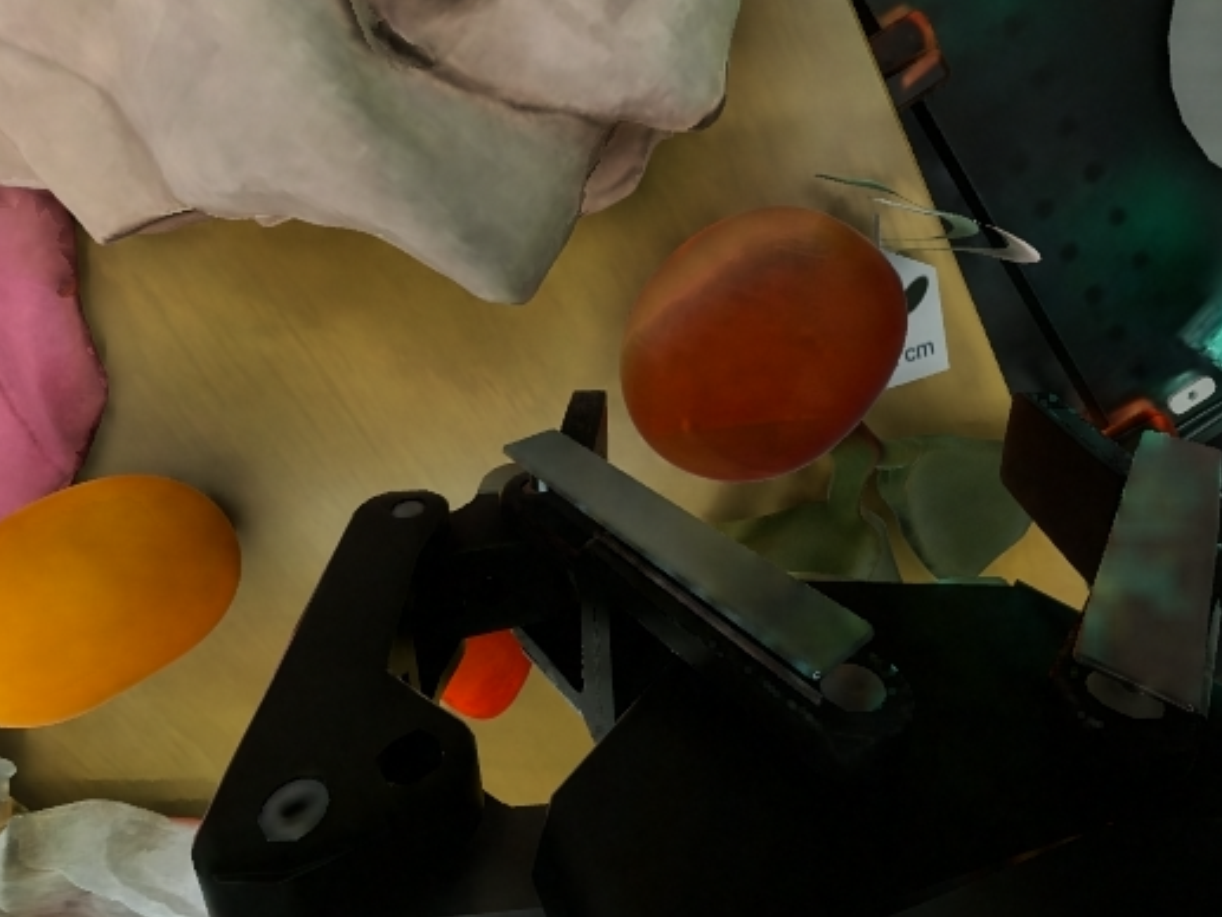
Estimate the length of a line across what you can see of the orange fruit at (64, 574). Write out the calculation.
True size: about 5.7 cm
Edges: (25, 506), (130, 687)
Apparent size = sqrt((130 - 25)^2 + (687 - 506)^2) = 209 px
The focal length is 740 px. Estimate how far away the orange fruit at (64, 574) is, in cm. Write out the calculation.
Depth = focal length * true size / apparent size = 740 * 5.7 / 209 = 20.2 cm
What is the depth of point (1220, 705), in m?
0.076
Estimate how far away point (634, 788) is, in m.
0.068
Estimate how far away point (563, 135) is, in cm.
16.6
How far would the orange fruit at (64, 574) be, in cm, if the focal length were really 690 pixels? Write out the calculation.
Depth = focal length * true size / apparent size = 690 * 5.7 / 209 = 18.8 cm
